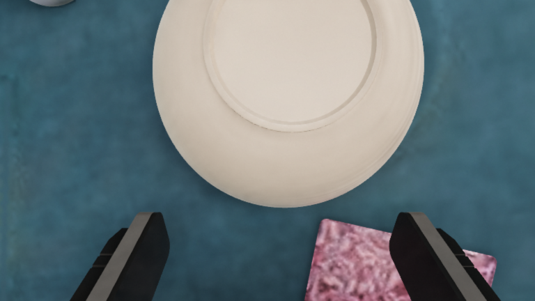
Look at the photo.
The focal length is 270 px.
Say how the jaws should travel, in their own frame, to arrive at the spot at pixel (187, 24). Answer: Left 0.028 m, up 0.068 m and forward 0.009 m.
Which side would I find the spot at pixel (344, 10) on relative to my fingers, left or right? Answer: Right.
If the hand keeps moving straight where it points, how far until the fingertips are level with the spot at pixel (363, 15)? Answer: 0.005 m.
